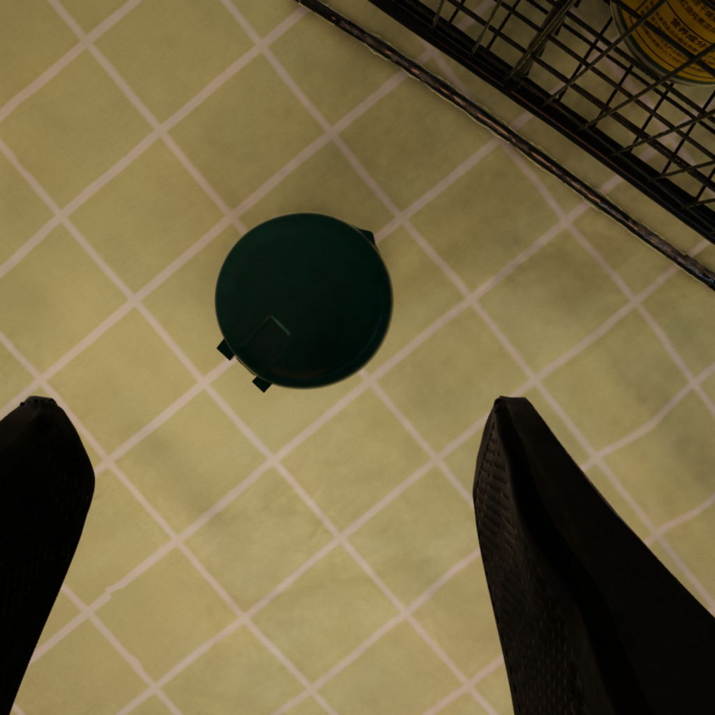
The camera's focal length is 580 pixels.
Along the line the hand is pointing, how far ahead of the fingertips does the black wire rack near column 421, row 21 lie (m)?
around 0.122 metres

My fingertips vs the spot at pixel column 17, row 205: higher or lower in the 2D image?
lower

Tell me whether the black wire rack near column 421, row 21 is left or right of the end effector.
right

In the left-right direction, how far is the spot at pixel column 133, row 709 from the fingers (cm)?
7.5 centimetres to the left

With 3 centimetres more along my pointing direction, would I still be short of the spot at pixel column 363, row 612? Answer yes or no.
yes

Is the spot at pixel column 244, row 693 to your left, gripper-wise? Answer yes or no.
yes

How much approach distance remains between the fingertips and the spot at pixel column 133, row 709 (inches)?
around 0.9 inches

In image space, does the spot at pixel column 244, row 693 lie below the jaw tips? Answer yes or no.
yes

